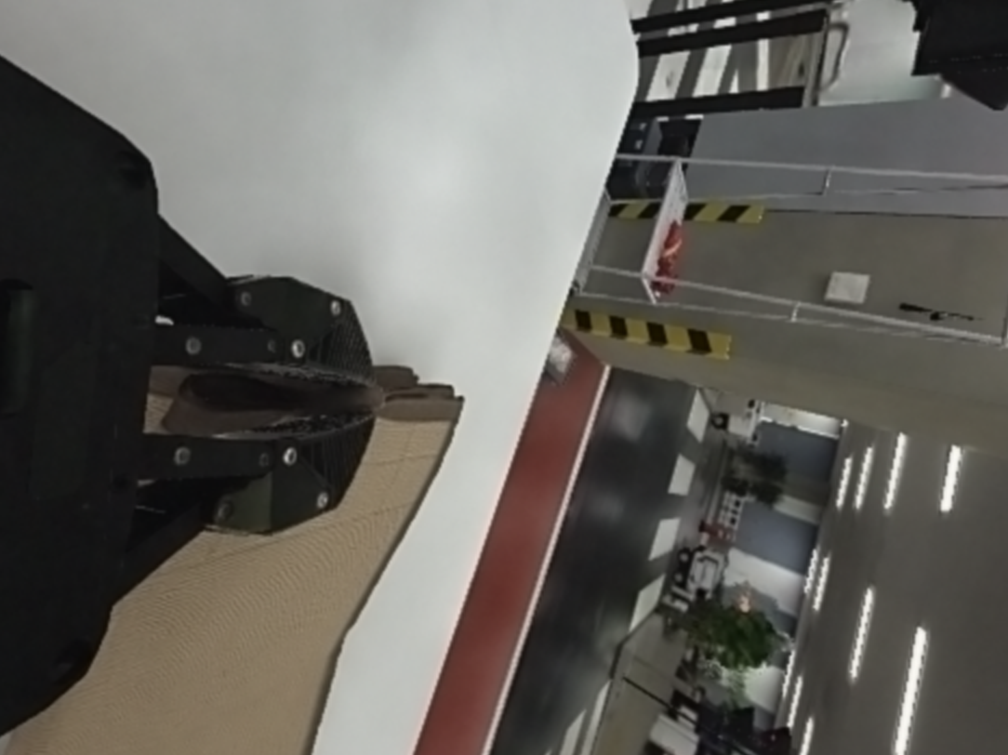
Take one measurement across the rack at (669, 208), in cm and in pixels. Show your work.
Real size ≈ 58.8 cm
Edge pixels: (792, 321), (811, 164)
Apparent size = √((811 - 792)² + (321 - 164)²) = 158 px
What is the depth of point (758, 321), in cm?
184.7
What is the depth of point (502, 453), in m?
0.486
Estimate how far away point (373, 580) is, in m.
0.292
